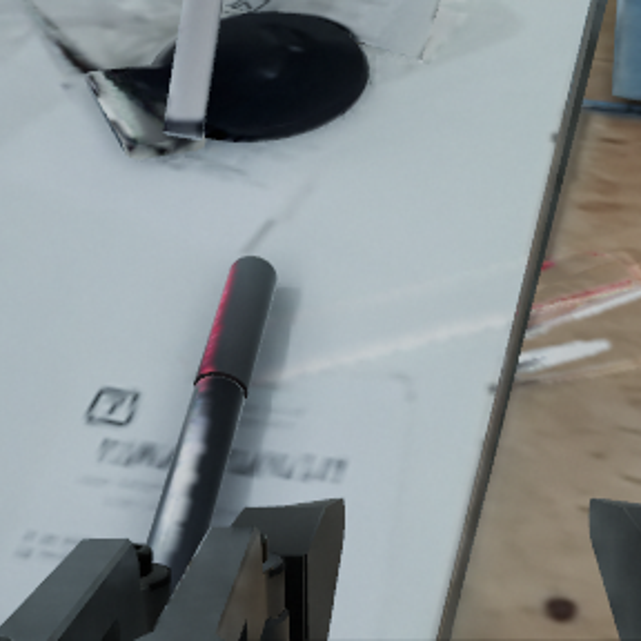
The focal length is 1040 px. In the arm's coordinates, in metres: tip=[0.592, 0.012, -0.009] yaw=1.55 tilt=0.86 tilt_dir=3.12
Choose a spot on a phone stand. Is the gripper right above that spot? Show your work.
Phone stand: pixel (270, 61)
Where the gripper would land: below the image
Offset right in the image ≈ -0.071 m
Offset up in the image ≈ 0.255 m
Image right, in the arm's axes = (cos(yaw), sin(yaw)) = (cos(1.55), sin(1.55)) = (0.021, 1.000)
Image up, in the arm's axes = (-sin(yaw), cos(yaw)) = (-1.000, 0.021)
Move = offset right * image right + offset up * image up = -0.071 * (0.021, 1.000) + 0.255 * (-1.000, 0.021) = (-0.256, -0.066) m
New position = tip + move = (0.592, 0.012) + (-0.256, -0.066) = (0.336, -0.054) m
Distance to move = sqrt((-0.256)^2 + (-0.066)^2) = 0.264 m
Lined up (within 0.02 m)? 0.264 >= 0.02, so no
